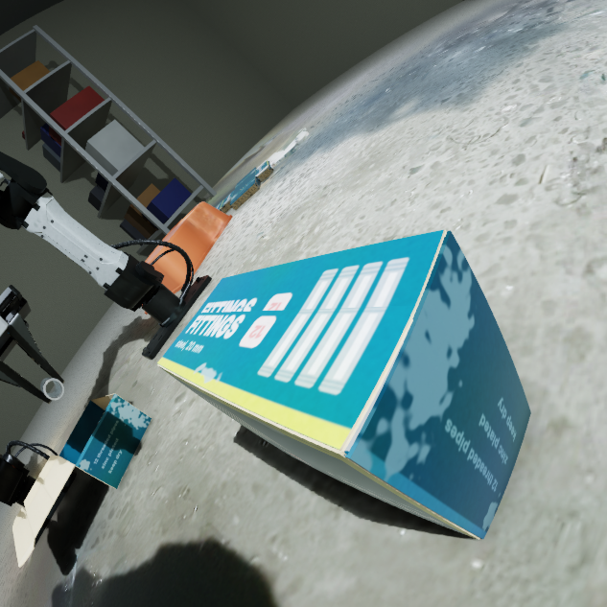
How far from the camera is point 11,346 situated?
0.272 metres

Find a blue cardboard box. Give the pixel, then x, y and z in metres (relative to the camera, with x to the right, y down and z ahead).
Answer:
(349, 342), at (0.011, 0.009, 0.080)

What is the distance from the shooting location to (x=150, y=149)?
1.830 meters

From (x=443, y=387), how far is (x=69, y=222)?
0.597 m

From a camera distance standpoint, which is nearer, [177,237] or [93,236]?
[93,236]

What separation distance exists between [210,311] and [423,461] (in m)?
0.124

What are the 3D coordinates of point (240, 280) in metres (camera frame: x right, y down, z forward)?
(-0.031, -0.011, 0.166)

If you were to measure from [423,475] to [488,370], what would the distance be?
0.134 ft

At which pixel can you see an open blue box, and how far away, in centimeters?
(120, 432), 37.0 centimeters

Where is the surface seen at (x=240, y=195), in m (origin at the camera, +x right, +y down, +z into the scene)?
(-0.190, -0.332, 1.018)

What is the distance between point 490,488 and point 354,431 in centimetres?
8.7

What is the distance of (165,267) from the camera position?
0.794 meters

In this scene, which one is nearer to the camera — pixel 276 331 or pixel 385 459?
pixel 385 459

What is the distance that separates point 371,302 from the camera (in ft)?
0.280

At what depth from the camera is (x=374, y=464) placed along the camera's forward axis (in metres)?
0.063

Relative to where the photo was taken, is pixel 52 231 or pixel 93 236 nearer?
pixel 52 231

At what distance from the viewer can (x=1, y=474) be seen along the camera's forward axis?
0.371 meters

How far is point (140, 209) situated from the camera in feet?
5.719

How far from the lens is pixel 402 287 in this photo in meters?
0.081
